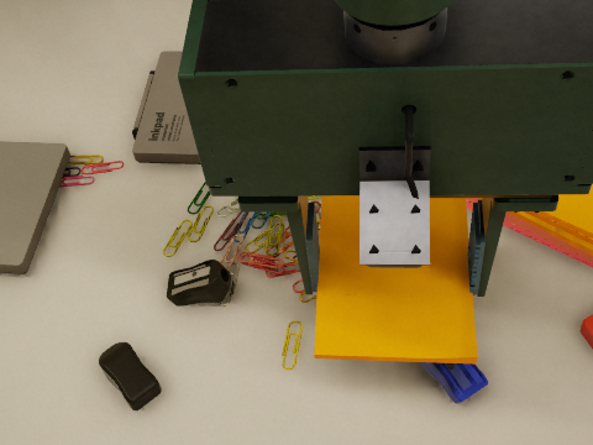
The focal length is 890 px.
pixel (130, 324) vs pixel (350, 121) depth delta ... 0.176 m
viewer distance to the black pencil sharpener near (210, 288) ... 0.496 m
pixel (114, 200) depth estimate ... 0.565 m
